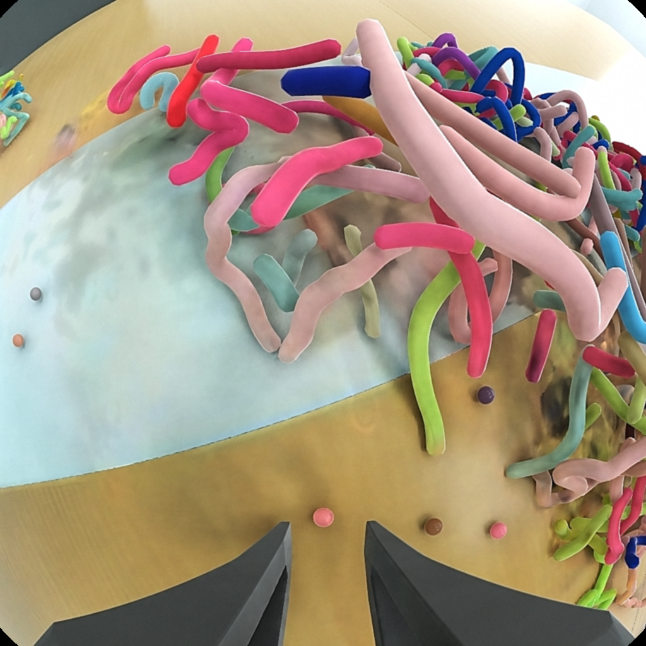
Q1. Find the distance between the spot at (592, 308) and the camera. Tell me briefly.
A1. It's about 3.5cm away.

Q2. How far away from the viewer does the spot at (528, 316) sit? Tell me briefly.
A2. Around 11.3cm.

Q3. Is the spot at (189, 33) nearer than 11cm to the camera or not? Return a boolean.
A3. False

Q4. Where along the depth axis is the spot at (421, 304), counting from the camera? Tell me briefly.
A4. The depth is 8.7cm.

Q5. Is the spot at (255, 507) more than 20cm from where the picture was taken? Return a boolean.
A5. False

